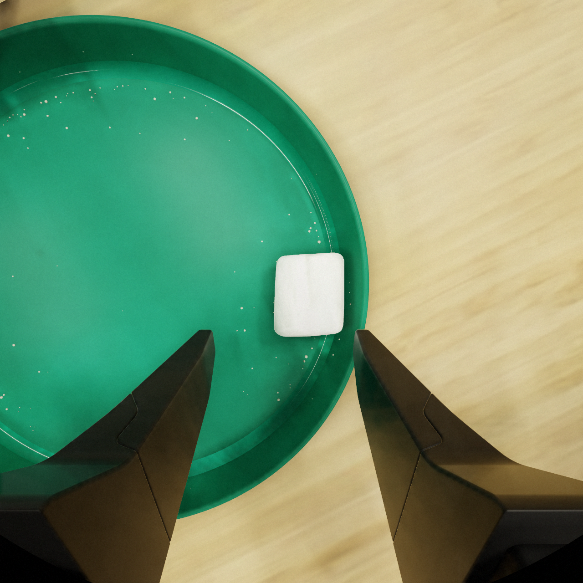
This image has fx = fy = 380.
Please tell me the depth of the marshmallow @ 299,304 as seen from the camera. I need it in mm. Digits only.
133
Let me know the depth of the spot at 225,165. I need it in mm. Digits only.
150
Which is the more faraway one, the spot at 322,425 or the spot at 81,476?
spot at 322,425
